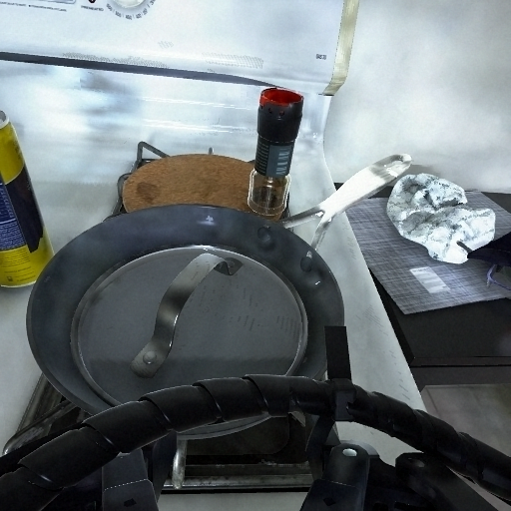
Judging by the wrist camera, the tool tip reaches alignment with the spice shaker at 280,117 by moving up.
Measured from the fingertips, the grate at 181,453 is 8.2 cm away.
The three-part move needed to put the fingertips on the spot at pixel 352,254 is 11.5 cm to the right, 6.6 cm up and 25.6 cm forward.
The along-axis distance from the fingertips to the spice shaker at 280,117 works out to 17.0 cm.
The approach-axis offset between the TCP and the dark grey frying pan at 55,344 is 6.9 cm.
On the wrist cam picture, the spot at pixel 228,215 is away from where the fingers aim, vertically, by 10.3 cm up.
The distance separating the spot at pixel 286,118 from the fingertips is 25.6 cm.
On the wrist cam picture, the dark grey frying pan at 55,344 is away from where the fingers aim, vertically, by 1.4 cm up.
